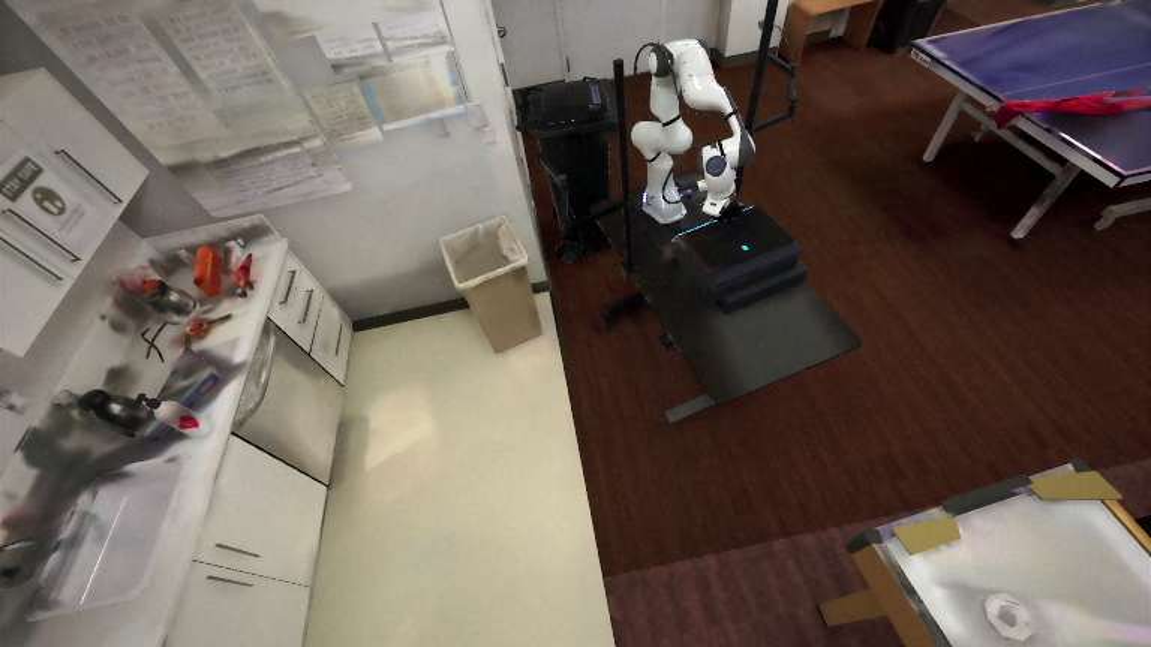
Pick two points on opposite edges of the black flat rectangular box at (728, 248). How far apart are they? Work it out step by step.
Actual span: about 37.5 cm
Edge pixels: (695, 262), (782, 227)
Span in pixels = sqrt((782 - 695)^2 + (262 - 227)^2) = 94 px
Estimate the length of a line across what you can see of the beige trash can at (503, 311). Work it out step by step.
Actual span: about 33.9 cm
Edge pixels: (478, 323), (534, 298)
Span in pixels = sqrt((534 - 478)^2 + (323 - 298)^2) = 61 px
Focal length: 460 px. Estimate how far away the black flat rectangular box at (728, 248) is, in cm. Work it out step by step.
Depth = focal length * actual span / span in pixels = 460 * 37.5 / 94 = 183.5 cm
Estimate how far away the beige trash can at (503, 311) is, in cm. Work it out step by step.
Depth = focal length * actual span / span in pixels = 460 * 33.9 / 61 = 255.6 cm
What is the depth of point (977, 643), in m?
1.155
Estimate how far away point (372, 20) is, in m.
1.719
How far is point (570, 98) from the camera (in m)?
2.457
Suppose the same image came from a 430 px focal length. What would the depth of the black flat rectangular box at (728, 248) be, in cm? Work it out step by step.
Depth = focal length * actual span / span in pixels = 430 * 37.5 / 94 = 171.5 cm
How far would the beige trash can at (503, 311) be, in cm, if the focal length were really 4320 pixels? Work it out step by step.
Depth = focal length * actual span / span in pixels = 4320 * 33.9 / 61 = 2400.8 cm
